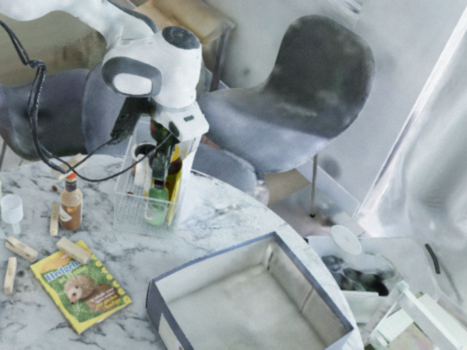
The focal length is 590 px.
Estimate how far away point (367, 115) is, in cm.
226.6
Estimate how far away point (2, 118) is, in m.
1.683
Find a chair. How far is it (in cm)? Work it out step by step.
Position in the image: (268, 125)
Edge pixels: (249, 169), (347, 28)
Apparent size = √((347 − 249)² + (169 − 28)²) = 172 px
Physical size ≈ 61.1 cm
Distance = focal length × physical size / apparent size = 590 × 61.1 / 172 = 209.6 cm
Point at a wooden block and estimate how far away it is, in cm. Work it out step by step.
Position in the image: (83, 259)
Edge pixels: (58, 241), (88, 260)
Apparent size = √((88 − 58)² + (260 − 241)²) = 36 px
Physical size ≈ 7.9 cm
Distance = focal length × physical size / apparent size = 590 × 7.9 / 36 = 129.5 cm
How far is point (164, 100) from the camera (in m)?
1.080
